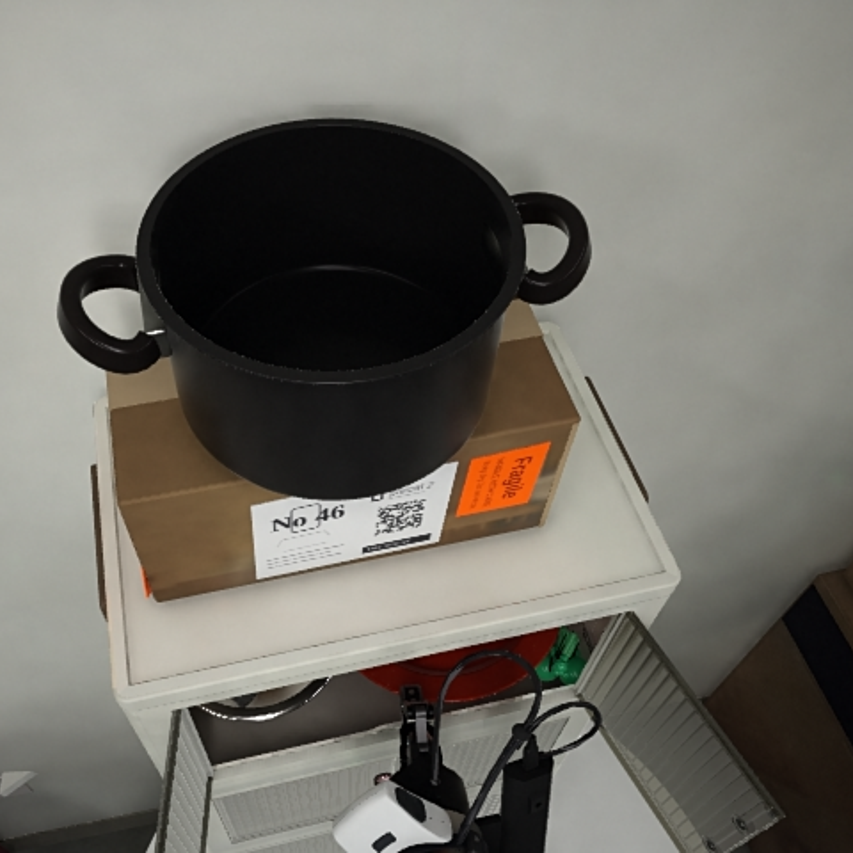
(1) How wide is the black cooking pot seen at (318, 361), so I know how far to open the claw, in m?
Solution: 0.255
